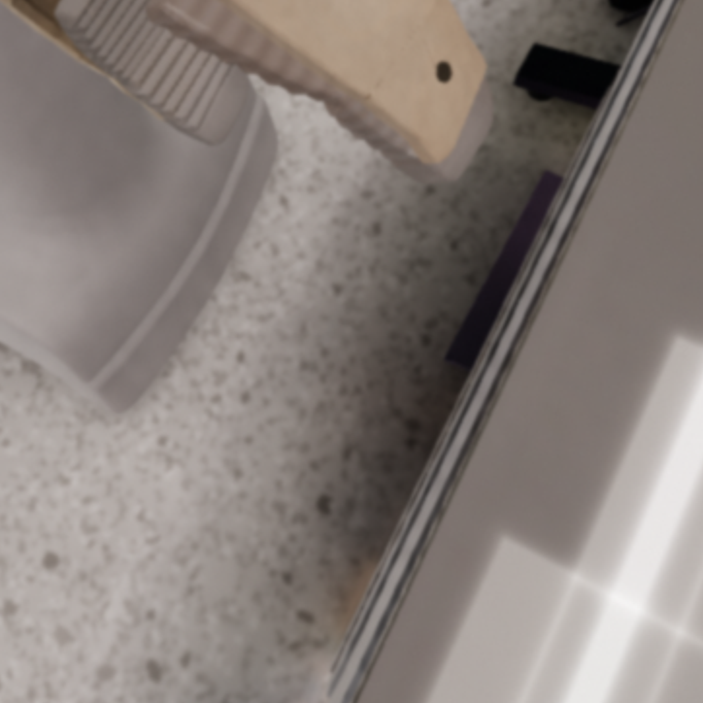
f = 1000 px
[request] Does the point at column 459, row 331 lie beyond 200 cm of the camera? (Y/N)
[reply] N.
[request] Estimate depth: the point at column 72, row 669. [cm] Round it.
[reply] The point at column 72, row 669 is at a depth of 106 cm.
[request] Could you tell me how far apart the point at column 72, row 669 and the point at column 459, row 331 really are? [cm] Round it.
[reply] The distance separating the point at column 72, row 669 and the point at column 459, row 331 is roughly 55 cm.
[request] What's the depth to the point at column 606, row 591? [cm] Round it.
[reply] The distance between the lens and the point at column 606, row 591 is 26 cm.
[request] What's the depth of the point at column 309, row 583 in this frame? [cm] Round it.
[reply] The estimated depth of the point at column 309, row 583 from the camera is 108 cm.
